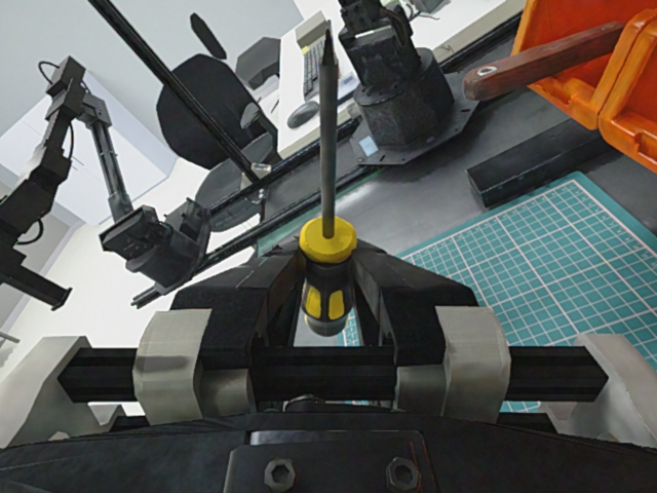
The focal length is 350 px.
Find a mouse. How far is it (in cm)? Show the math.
Position in the image: (299, 115)
Endpoints: (289, 128), (316, 101)
Size in the image = √((316 − 289)² + (128 − 101)²) = 38 px
True size ≈ 9.1 cm
Depth = focal length × true size / size in the image = 350 × 9.1 / 38 = 83.8 cm
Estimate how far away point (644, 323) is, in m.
0.257
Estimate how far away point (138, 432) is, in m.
0.062
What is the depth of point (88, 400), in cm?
8.8
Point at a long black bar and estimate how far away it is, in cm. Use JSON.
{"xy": [582, 143], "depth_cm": 35.4}
